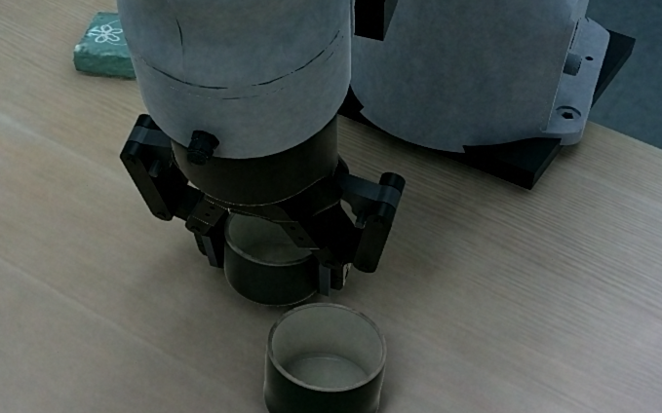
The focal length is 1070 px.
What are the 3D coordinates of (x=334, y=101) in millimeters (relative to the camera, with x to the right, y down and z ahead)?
(2, -42, 427)

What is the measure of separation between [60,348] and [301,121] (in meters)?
0.209

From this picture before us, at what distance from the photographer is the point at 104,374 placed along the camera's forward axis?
0.533 meters

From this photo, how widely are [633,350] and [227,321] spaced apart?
21.8cm

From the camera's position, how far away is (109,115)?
2.310 ft

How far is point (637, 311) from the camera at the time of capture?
60.2 centimetres

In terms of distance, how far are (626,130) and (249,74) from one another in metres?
1.723

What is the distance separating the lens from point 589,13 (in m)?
2.340

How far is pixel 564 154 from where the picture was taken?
71.3 cm

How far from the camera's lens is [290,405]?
0.497 meters

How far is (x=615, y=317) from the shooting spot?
1.957ft

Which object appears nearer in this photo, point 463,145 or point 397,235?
point 397,235

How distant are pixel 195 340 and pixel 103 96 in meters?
0.233

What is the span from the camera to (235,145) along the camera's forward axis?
0.416 metres

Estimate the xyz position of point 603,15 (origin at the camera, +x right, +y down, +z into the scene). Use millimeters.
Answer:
(589, -413, 2339)

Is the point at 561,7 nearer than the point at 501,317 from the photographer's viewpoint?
No

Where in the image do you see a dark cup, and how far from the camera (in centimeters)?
[299,388], 48.7 centimeters
